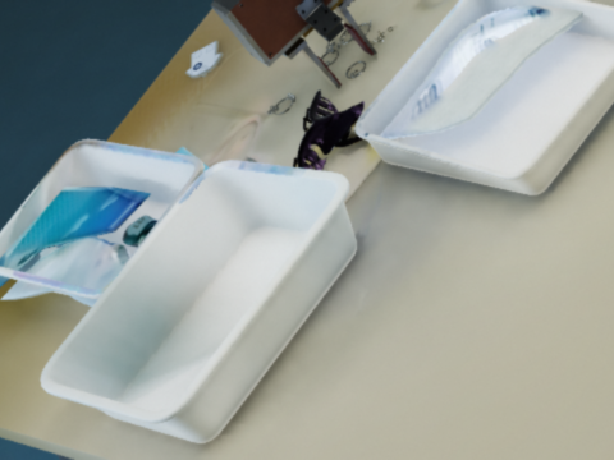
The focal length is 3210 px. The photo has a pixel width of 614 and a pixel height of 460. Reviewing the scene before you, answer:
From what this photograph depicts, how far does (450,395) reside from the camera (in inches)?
119.63

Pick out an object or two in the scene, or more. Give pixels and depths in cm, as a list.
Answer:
- white basket (528, 110): 328.4 cm
- white bin (200, 295): 339.1 cm
- black hair clip (335, 133): 341.2 cm
- blue flat packet (99, 216): 353.7 cm
- white plastic tag (209, 54): 373.4 cm

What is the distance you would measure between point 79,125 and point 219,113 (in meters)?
1.742

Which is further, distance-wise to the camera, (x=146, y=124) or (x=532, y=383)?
(x=146, y=124)

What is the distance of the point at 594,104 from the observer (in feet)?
10.399

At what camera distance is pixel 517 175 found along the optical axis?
3121 millimetres

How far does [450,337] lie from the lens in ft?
10.172

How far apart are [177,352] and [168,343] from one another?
25 millimetres

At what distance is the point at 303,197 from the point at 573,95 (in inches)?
11.74

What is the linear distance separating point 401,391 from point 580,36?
46.8cm

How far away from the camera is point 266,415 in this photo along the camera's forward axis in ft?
10.452

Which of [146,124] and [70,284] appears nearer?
[70,284]

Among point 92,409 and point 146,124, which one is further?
point 146,124

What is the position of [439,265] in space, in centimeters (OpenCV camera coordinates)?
(13.2, 3.5, 319.3)

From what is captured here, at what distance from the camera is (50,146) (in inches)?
211.24

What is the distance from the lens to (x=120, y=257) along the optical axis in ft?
11.396

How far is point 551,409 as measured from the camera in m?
2.939

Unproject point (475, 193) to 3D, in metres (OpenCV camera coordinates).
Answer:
(0.170, -0.037, 3.242)
